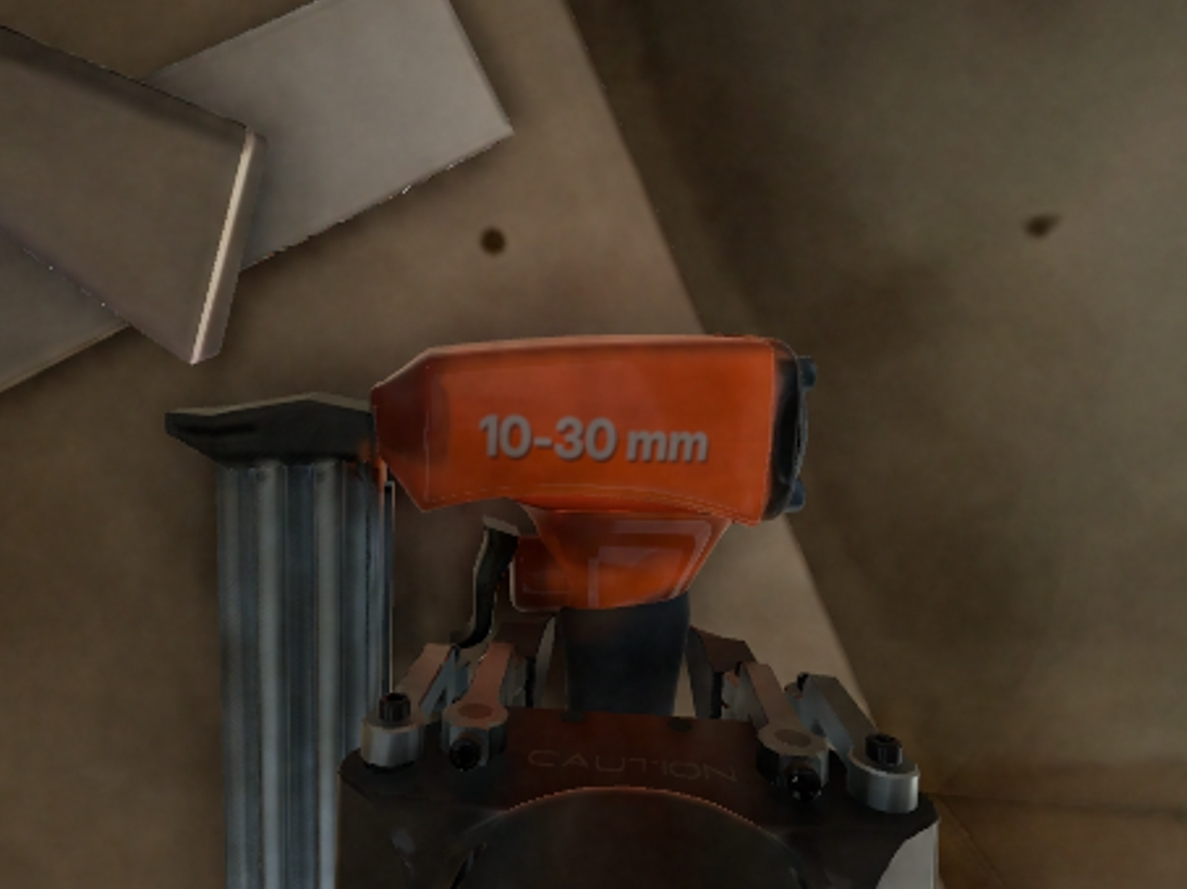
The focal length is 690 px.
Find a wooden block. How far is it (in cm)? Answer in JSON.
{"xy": [152, 207], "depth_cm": 16.9}
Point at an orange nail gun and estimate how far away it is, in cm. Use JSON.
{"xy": [639, 516], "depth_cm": 18.7}
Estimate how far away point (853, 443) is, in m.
0.336
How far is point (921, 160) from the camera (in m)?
0.276
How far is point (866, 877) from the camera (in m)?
0.092
